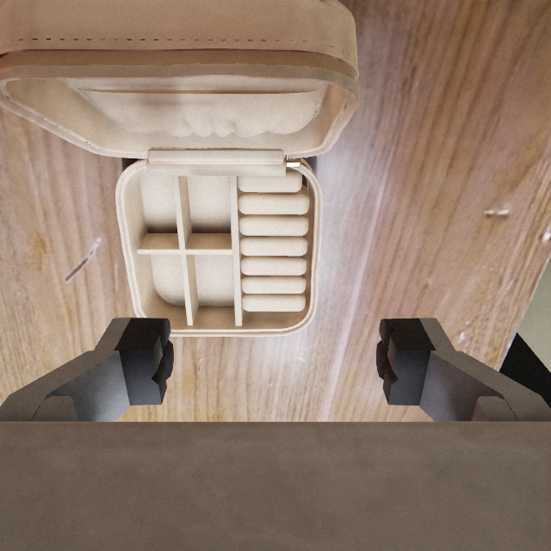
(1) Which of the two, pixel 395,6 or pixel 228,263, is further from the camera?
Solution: pixel 228,263
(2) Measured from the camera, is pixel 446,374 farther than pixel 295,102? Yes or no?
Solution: No
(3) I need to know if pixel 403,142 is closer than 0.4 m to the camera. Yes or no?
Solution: Yes
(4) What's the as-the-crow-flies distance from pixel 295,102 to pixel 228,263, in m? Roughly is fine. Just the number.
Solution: 0.12
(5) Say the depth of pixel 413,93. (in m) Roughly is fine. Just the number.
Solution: 0.22
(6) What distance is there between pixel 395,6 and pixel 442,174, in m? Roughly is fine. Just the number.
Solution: 0.08
